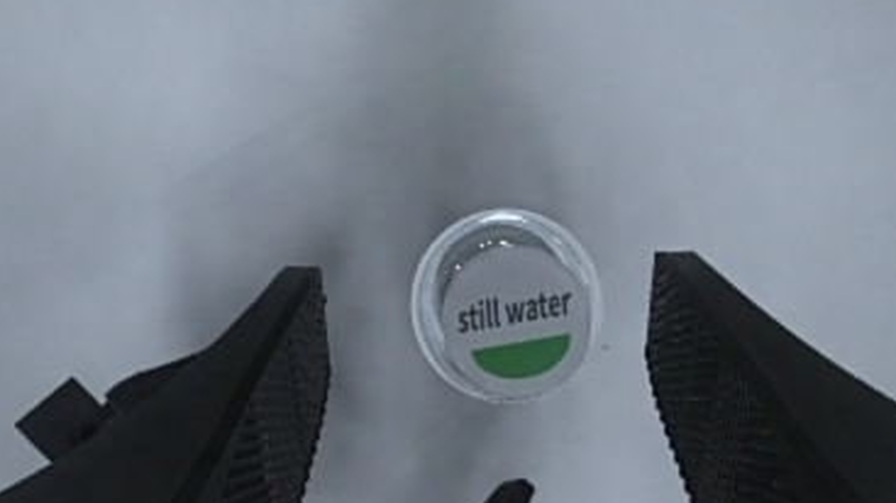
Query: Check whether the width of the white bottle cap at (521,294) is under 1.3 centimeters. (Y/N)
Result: N.
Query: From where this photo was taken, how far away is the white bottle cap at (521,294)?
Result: Roughly 15.1 centimeters.
